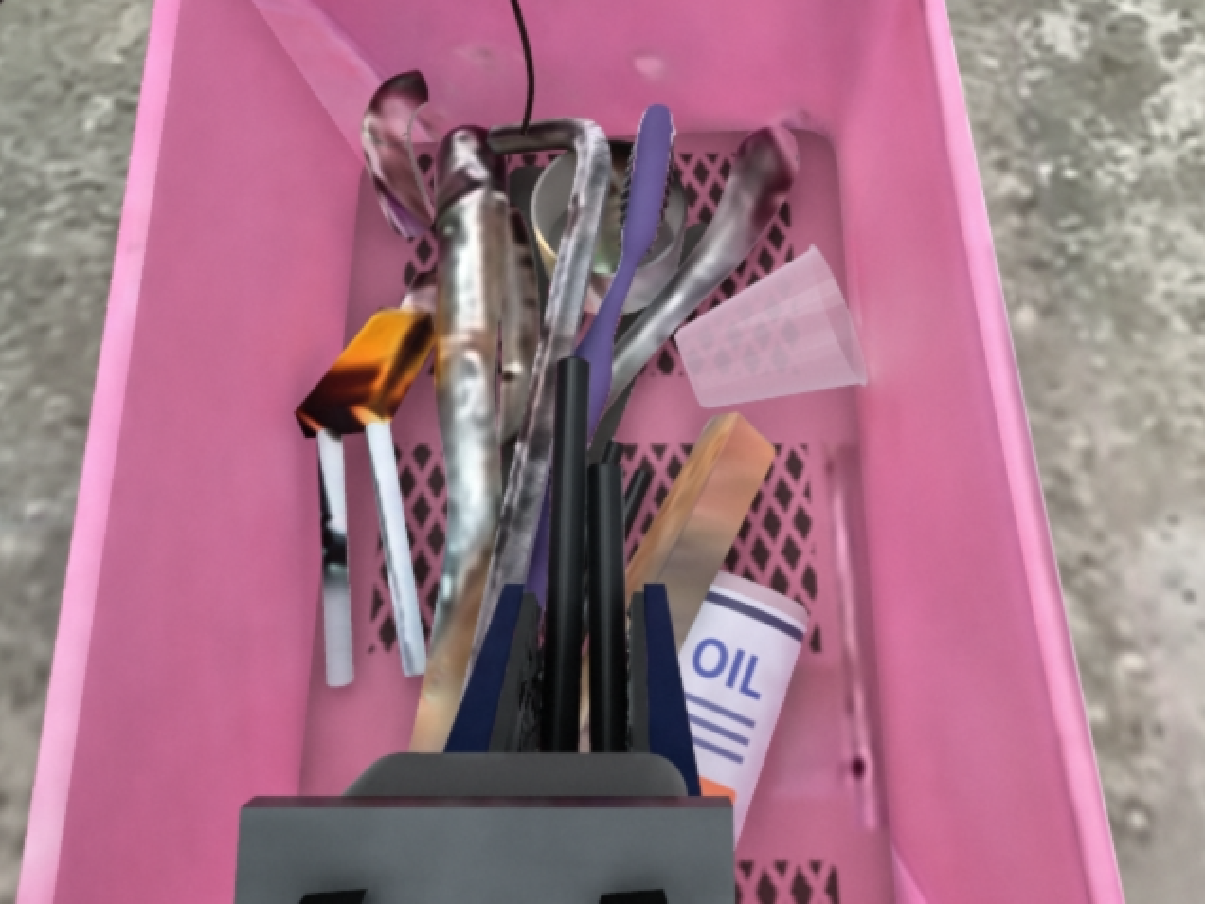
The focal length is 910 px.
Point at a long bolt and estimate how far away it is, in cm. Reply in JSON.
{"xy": [557, 647], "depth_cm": 16.0}
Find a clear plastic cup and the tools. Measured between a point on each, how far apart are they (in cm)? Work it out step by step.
Clear plastic cup: at (768, 334), depth ~ 29.3 cm
Tools: at (487, 237), depth ~ 31.6 cm
Gap across the image ~ 10.0 cm
Depth gap = 31.6 - 29.3 = 2.3 cm
Total distance = sqrt(gap across the image**2 + depth gap**2) = sqrt(10.0**2 + 2.3**2) = 10.3 cm
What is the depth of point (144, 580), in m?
0.20
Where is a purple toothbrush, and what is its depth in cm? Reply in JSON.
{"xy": [650, 175], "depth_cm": 29.8}
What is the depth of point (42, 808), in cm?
16.9
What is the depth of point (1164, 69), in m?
0.38
